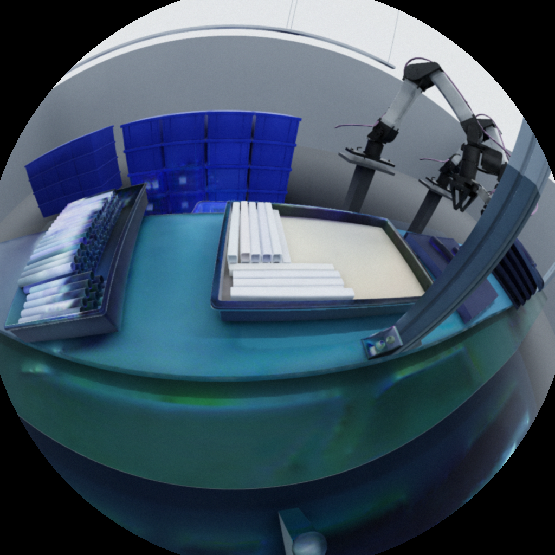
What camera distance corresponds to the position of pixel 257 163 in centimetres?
171.4

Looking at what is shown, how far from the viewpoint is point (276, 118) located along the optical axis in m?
1.400

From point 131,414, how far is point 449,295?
530mm

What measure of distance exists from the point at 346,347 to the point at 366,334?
0.053 meters

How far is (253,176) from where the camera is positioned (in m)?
1.807

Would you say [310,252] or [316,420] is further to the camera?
[310,252]

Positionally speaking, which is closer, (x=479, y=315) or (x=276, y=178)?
(x=479, y=315)

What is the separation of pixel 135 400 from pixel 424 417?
1.878ft

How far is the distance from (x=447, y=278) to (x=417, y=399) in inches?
11.52

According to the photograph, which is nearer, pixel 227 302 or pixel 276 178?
pixel 227 302

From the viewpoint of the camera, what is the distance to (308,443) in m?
0.254

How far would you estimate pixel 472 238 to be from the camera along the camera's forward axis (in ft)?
0.538

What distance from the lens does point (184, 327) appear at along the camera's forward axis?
11.82 inches

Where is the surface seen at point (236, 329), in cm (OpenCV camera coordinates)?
(-6.6, 8.4, 31.4)

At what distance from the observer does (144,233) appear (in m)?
0.440

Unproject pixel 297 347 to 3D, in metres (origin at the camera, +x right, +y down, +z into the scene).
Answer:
(0.031, 0.111, 0.308)

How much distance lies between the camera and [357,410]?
298mm
